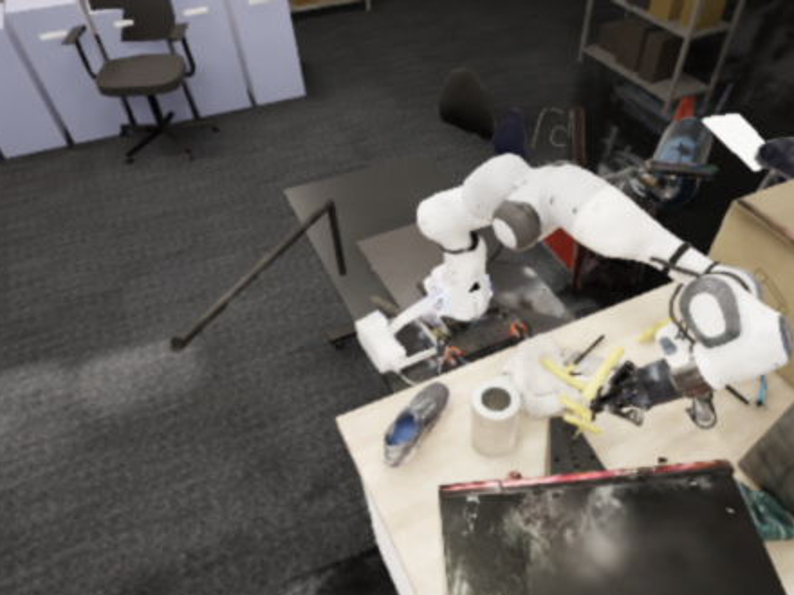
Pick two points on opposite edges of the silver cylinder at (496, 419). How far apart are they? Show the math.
Actual size ≈ 9.6 cm
Opposite edges: (471, 418), (517, 420)
Size in pixels = √((517 − 471)² + (420 − 418)²) = 46 px
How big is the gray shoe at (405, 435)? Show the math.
Actual size ≈ 23.4 cm
Opposite edges: (384, 463), (444, 384)
Size in pixels = √((444 − 384)² + (463 − 384)²) = 99 px
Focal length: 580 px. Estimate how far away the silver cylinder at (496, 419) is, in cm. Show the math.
Depth = focal length × actual size ÷ size in pixels = 580 × 9.6 ÷ 46 = 121.0 cm
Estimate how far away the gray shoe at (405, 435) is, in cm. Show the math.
Depth = focal length × actual size ÷ size in pixels = 580 × 23.4 ÷ 99 = 137.1 cm
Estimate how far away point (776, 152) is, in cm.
213.6
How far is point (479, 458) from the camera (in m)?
1.269
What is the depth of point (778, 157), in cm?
213.8
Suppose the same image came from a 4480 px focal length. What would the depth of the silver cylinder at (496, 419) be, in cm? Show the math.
Depth = focal length × actual size ÷ size in pixels = 4480 × 9.6 ÷ 46 = 935.0 cm
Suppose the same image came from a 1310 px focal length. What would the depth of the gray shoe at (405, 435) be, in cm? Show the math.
Depth = focal length × actual size ÷ size in pixels = 1310 × 23.4 ÷ 99 = 309.6 cm
